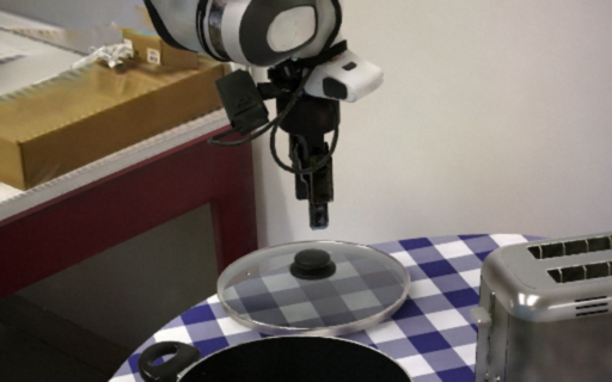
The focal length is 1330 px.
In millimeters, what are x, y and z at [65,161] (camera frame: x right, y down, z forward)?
(-387, -47, 2146)

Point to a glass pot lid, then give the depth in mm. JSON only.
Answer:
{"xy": [281, 295], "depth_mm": 1645}

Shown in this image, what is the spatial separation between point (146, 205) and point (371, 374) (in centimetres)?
96.2

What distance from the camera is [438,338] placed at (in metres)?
1.59

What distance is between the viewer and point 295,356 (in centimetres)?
140.0

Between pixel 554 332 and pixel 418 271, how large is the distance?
0.47 metres

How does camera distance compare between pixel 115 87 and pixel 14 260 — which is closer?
pixel 14 260

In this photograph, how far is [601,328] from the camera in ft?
4.24

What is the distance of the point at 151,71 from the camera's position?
235.3 cm

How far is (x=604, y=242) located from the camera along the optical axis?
139.5 cm

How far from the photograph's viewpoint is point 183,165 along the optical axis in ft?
7.54

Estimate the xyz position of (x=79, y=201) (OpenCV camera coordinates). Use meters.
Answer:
(-0.364, 0.016, 2.146)

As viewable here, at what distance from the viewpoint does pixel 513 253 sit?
1362 mm

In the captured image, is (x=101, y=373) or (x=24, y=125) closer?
(x=24, y=125)

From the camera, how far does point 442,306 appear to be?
5.441 feet

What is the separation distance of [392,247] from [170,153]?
0.59m

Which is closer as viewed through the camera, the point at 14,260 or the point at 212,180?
the point at 14,260

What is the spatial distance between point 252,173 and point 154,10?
0.99 m
